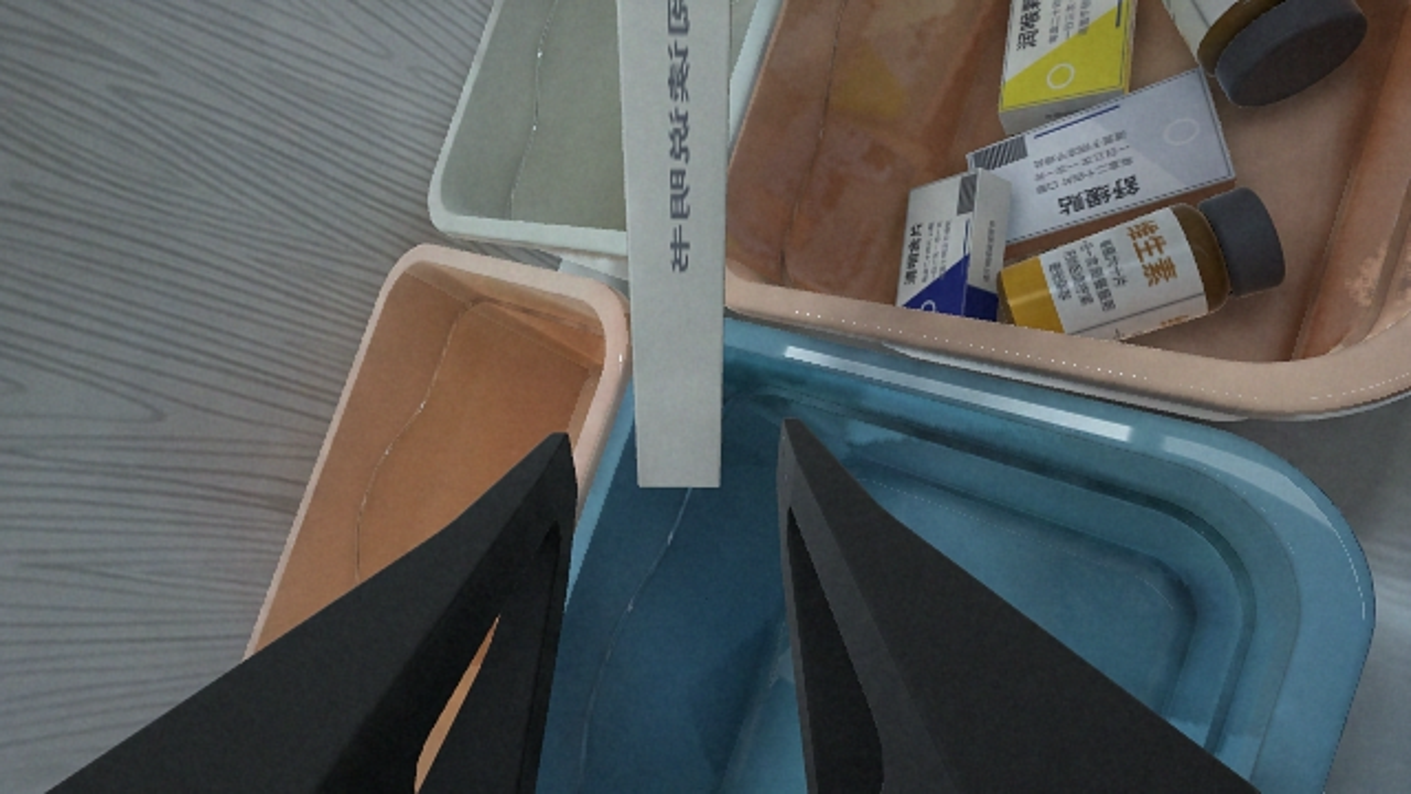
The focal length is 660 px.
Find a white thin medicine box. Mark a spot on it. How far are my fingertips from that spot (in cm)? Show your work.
Where the fingertips would meet: pixel (675, 452), depth ≈ 11.4 cm
White thin medicine box: pixel (691, 197), depth ≈ 11.0 cm
Ahead = object depth − fingertip depth = 11.0 − 11.4 = -0.4 cm
Right of the fingertips ≈ 0.3 cm
Down from the fingertips ≈ -4.3 cm
Straight-line distance = √(ahead² + right² + down²) = √((-0.4)² + 0.3² + (-4.3)²) = 4.3 cm
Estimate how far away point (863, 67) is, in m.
0.312
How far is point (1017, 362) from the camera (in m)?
0.188
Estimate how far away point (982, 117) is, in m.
0.387
